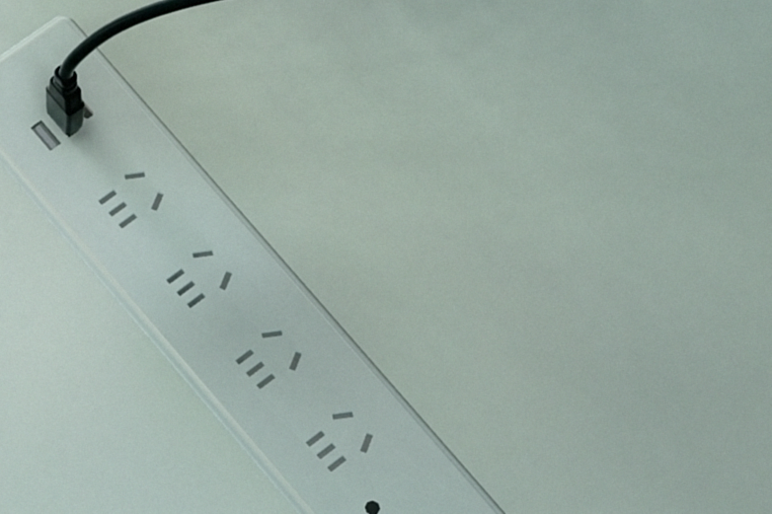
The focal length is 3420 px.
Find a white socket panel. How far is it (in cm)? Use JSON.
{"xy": [174, 281], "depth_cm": 131.8}
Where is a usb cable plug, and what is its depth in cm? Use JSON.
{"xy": [67, 109], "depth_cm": 131.7}
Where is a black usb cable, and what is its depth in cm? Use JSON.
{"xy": [83, 47], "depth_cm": 128.4}
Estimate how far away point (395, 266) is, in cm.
132.7
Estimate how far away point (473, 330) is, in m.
1.317
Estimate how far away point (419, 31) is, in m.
1.369
